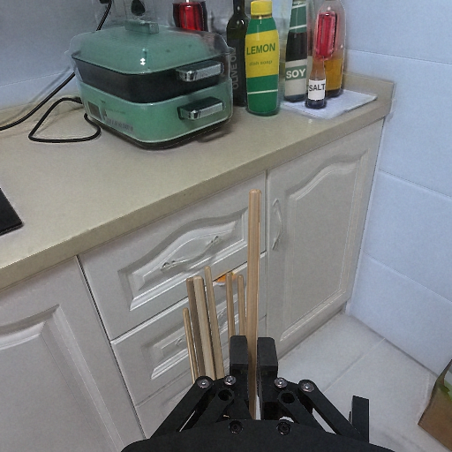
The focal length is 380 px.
[request] how wide would u say the green electric cooker at column 191, row 72 is
a. 26.1 centimetres
b. 6.9 centimetres
c. 16.8 centimetres
d. 10.7 centimetres
[reply] a
[request] What depth does the camera see the pale wooden chopstick at column 199, row 284 at?
a. 57.0 centimetres
b. 39.1 centimetres
c. 83.1 centimetres
d. 26.8 centimetres
[reply] d
